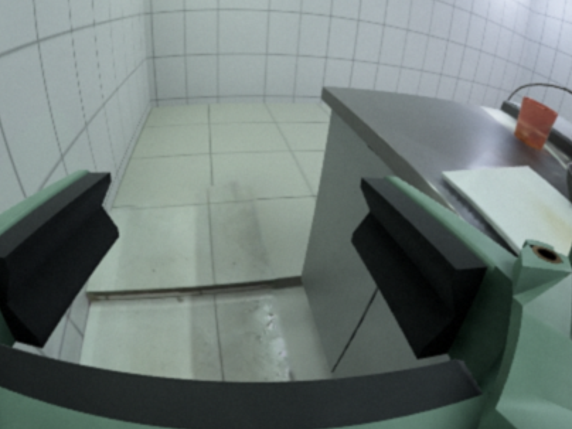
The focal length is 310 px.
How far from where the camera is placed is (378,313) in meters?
0.658

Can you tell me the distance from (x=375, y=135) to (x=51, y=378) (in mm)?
620

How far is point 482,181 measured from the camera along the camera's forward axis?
439mm

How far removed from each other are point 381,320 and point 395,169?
1.091 feet

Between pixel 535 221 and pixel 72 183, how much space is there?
0.525 m

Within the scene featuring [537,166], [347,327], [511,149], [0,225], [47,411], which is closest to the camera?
[47,411]

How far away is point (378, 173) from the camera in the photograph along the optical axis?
2.091ft

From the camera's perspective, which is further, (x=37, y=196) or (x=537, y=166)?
(x=537, y=166)

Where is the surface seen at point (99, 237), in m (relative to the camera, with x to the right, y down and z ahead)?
(-0.052, 0.007, 0.077)

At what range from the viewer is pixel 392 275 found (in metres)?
0.072

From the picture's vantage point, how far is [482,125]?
76.2cm

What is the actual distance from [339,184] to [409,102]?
317 millimetres

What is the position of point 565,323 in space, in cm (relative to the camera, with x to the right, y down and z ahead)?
(3.5, 1.3, 2.6)

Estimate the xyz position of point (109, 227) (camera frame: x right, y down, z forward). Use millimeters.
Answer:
(-53, 4, 84)

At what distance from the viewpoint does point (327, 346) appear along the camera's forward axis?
3.216 feet

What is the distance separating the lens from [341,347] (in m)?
0.863

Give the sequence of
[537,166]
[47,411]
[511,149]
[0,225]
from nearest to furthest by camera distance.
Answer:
[47,411]
[0,225]
[537,166]
[511,149]

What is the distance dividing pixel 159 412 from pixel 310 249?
3.680ft

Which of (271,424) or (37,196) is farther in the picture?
(37,196)

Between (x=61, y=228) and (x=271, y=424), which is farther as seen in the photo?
(x=61, y=228)

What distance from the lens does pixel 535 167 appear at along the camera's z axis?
1.905 ft

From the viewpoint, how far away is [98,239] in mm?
76
